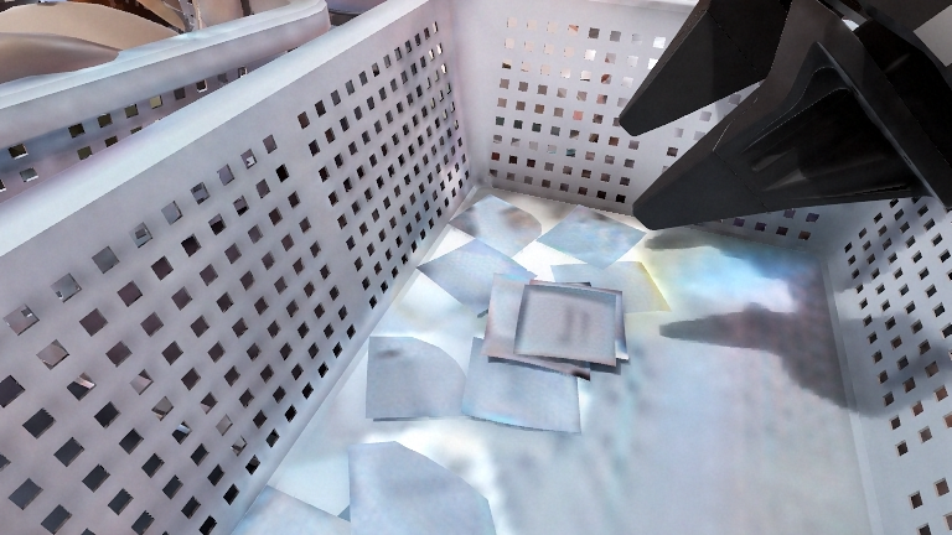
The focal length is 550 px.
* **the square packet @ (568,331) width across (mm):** 46
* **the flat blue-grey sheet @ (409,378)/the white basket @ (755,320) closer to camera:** flat blue-grey sheet
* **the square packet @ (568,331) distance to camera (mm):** 258
